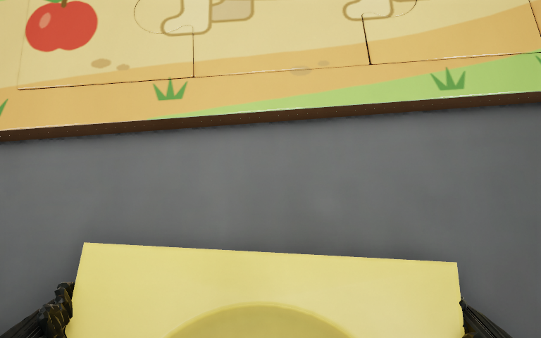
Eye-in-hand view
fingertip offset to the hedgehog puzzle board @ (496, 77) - Right by 5.1 cm, up by 2.3 cm and forward by 5.2 cm.
